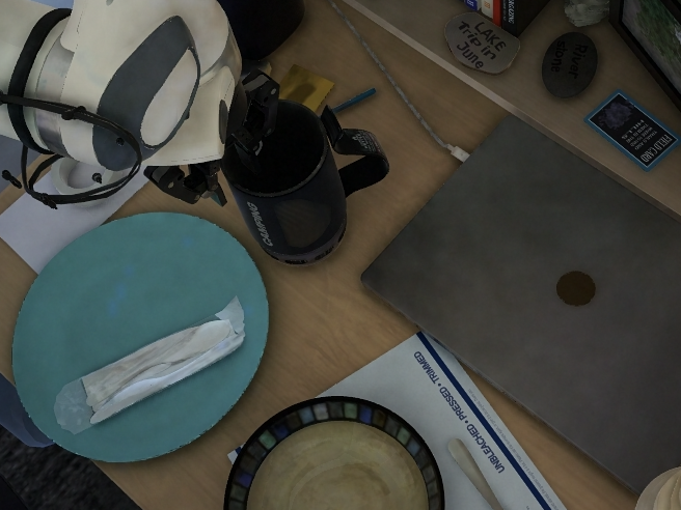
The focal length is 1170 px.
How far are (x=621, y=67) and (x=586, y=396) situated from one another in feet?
1.212

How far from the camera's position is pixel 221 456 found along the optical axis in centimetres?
114.1

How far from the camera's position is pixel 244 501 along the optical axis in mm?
1075

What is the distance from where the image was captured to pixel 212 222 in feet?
4.109

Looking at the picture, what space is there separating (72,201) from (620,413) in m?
0.553

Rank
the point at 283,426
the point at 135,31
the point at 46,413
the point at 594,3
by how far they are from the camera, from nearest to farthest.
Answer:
1. the point at 135,31
2. the point at 283,426
3. the point at 46,413
4. the point at 594,3

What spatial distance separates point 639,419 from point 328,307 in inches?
12.83

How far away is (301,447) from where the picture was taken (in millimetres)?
1106

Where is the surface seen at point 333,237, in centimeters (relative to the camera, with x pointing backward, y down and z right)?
(-117.7, -1.7, -0.7)

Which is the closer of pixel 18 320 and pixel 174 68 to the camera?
pixel 174 68

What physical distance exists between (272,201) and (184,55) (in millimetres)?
301

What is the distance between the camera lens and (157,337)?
1198 mm

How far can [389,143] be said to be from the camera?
49.73 inches

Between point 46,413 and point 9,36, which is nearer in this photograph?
point 9,36

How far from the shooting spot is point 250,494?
1082 millimetres

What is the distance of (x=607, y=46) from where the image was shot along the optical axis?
125.6cm

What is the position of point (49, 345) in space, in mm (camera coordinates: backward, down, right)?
(-1209, 94, -302)
